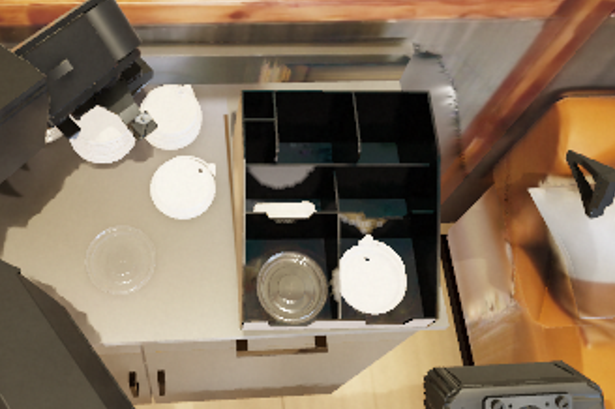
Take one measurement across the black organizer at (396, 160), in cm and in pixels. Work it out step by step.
Actual size ≈ 30.3 cm
Edges: (336, 90), (336, 328)
Apparent size = 328 − 90 = 238 px
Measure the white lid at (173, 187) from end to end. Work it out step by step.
Actual size ≈ 9.1 cm
Edges: (150, 187), (215, 187)
Apparent size = 215 − 150 = 65 px
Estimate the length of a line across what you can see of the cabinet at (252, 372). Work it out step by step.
Actual size ≈ 39.6 cm
Edges: (150, 378), (369, 367)
Apparent size = √((369 − 150)² + (378 − 367)²) = 219 px
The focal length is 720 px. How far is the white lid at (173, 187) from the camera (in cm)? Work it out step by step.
Depth = focal length × actual size / apparent size = 720 × 9.1 / 65 = 100.8 cm
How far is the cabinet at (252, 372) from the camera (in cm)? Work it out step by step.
Depth = focal length × actual size / apparent size = 720 × 39.6 / 219 = 130.2 cm
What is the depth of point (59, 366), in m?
0.470
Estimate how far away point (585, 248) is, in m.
1.218
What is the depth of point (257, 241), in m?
0.991
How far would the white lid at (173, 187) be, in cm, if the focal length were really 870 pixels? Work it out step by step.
Depth = focal length × actual size / apparent size = 870 × 9.1 / 65 = 121.8 cm
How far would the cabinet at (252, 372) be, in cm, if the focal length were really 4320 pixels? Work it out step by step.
Depth = focal length × actual size / apparent size = 4320 × 39.6 / 219 = 781.2 cm
